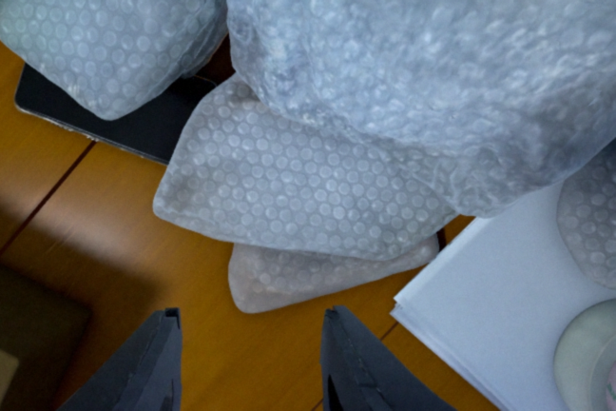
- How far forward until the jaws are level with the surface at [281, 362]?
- roughly 20.2 centimetres
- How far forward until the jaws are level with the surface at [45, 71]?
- roughly 24.8 centimetres
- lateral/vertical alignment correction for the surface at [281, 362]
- right 2.6 centimetres and down 24.6 centimetres
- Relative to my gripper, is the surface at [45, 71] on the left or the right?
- left
